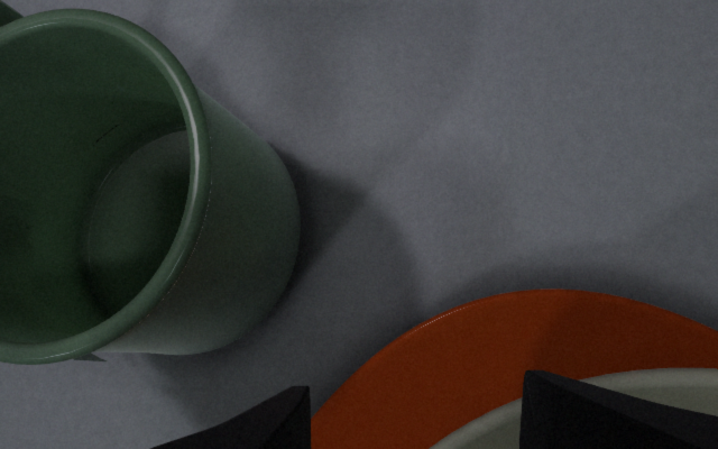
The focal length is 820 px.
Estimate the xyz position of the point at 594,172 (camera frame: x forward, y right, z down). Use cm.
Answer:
(23.9, 6.8, -1.5)

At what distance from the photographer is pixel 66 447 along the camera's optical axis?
274 millimetres

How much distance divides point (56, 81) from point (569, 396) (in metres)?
0.187

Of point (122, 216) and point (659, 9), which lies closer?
point (659, 9)

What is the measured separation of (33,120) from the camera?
0.241 m

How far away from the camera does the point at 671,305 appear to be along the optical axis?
0.226m

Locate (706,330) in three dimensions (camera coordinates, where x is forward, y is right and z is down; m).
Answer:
(0.205, 0.087, 0.026)

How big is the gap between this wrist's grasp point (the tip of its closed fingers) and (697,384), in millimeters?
61

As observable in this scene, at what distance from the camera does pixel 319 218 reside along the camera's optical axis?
0.263 metres

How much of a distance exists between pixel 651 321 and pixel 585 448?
0.130 metres

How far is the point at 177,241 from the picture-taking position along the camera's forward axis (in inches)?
7.31

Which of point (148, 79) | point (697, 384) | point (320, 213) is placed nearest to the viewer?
point (697, 384)

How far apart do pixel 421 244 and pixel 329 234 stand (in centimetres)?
3.0

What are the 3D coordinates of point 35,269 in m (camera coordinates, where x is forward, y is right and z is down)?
(0.253, -0.099, 0.014)

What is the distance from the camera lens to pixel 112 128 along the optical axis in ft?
0.882

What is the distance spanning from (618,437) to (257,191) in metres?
0.158

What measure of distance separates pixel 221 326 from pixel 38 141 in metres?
0.079

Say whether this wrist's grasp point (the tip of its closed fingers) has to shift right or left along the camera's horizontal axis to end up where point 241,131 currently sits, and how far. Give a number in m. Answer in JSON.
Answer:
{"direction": "left", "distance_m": 0.041}

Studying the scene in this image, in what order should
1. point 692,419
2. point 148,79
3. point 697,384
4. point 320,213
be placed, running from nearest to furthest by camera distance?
point 692,419, point 697,384, point 148,79, point 320,213

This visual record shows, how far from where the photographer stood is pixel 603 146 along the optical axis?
240 mm

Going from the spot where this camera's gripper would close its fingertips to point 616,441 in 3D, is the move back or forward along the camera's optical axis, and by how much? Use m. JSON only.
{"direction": "back", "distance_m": 0.042}

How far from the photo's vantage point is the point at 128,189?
0.923ft

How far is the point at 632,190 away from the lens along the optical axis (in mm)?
235

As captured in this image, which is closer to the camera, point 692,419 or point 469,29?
point 692,419

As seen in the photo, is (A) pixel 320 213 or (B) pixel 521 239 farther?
(A) pixel 320 213

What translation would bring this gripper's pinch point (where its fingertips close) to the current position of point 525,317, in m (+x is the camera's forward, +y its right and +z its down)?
(0.098, 0.036, -0.004)

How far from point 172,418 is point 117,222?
6.8 centimetres
